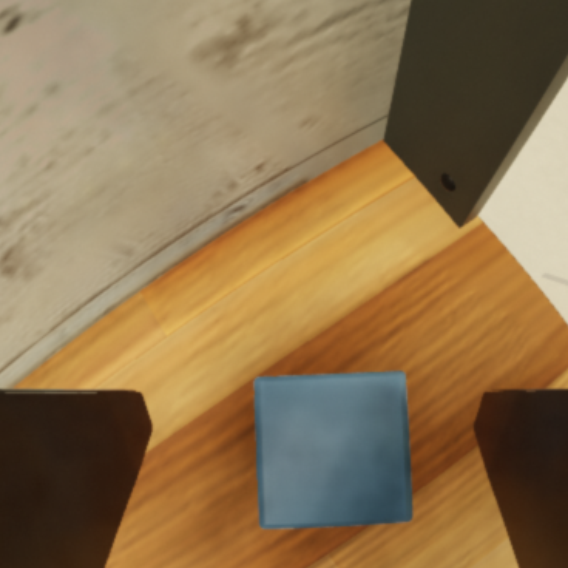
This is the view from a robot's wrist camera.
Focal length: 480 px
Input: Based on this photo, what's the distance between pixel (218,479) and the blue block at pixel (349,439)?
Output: approx. 2.8in
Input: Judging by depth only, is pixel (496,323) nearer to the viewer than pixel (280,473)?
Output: nope
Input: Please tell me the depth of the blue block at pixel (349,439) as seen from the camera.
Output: approx. 3.3in
